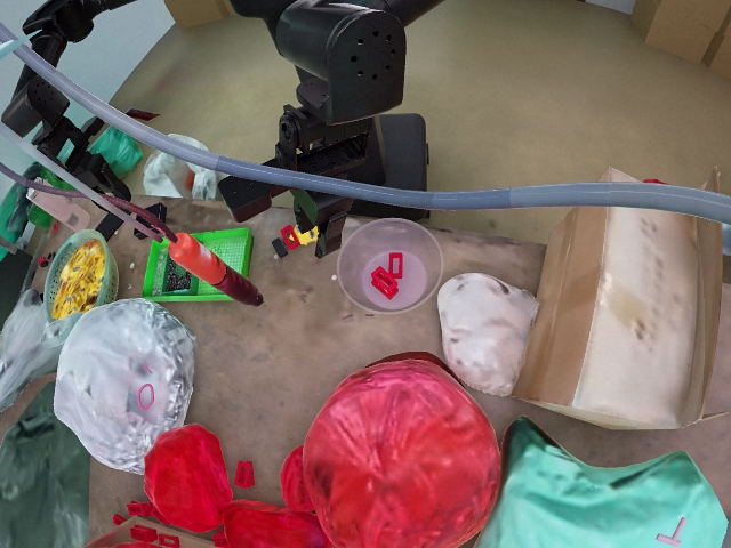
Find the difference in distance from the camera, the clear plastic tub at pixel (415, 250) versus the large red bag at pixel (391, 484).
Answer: 0.254 m
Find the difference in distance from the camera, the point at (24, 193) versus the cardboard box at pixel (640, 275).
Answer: 0.490 m
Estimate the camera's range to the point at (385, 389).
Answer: 0.472 m
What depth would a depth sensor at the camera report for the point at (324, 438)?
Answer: 0.448 m
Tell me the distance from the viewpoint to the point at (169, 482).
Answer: 0.442 m
